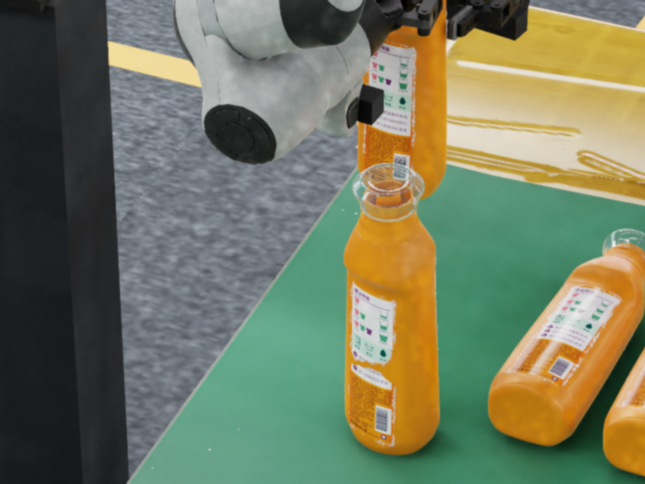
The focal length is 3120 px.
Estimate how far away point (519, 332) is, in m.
3.038
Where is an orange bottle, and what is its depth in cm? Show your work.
Pixel: (587, 336)
Edge pixels: (536, 321), (612, 369)
Size in pixels = √((612 − 536)² + (369 − 321)²) = 90 px
Actual size ≈ 8.5 cm
Distance from the camera = focal length × actual size ÷ size in pixels = 3120 × 8.5 ÷ 90 = 294.7 cm
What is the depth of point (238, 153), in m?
2.761
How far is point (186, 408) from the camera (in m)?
2.931
